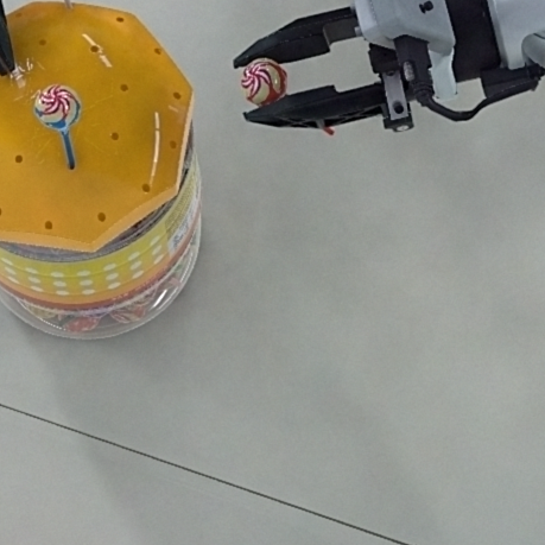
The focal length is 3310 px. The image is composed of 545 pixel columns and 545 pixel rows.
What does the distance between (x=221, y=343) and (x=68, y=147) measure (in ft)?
0.826

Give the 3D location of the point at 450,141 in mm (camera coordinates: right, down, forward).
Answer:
(111, -82, 2073)

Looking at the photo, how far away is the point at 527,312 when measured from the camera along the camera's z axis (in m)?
2.032

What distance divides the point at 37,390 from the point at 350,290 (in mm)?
202

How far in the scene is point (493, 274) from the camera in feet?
6.698

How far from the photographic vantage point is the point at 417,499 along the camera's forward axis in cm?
199.4

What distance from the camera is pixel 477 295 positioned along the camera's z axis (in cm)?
203.7

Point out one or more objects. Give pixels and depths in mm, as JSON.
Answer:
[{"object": "blue lollipop", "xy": [61, 115], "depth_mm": 1774}, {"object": "red lollipop", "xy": [266, 76], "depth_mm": 1793}]

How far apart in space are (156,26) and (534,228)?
0.276 metres

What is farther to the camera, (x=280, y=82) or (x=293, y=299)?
(x=293, y=299)

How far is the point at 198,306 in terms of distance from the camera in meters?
2.042

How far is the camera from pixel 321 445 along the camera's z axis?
2.008m

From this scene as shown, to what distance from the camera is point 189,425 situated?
2.015 metres

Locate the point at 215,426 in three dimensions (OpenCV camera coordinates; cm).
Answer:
(-3.5, 9.4, 201.4)

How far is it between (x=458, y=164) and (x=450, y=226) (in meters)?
0.042

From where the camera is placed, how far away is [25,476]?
200.8 centimetres

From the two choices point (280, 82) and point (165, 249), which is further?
point (165, 249)
